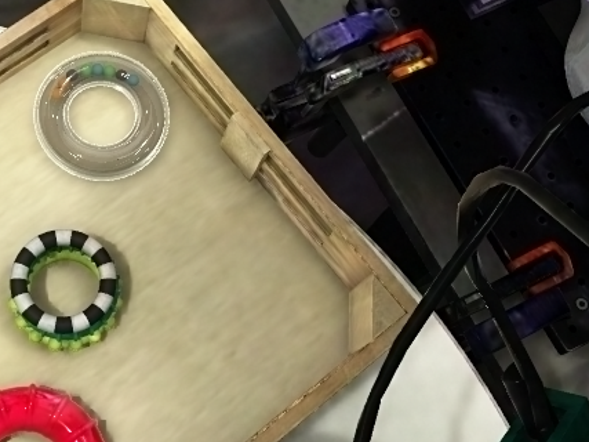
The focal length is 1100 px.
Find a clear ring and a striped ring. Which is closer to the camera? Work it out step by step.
Clear ring: pixel (126, 73), depth ≈ 68.3 cm
Striped ring: pixel (15, 286), depth ≈ 62.0 cm
Depths: 62.0 < 68.3
Answer: striped ring
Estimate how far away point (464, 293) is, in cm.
78.6
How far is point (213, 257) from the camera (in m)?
0.671
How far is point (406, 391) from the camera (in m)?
0.656
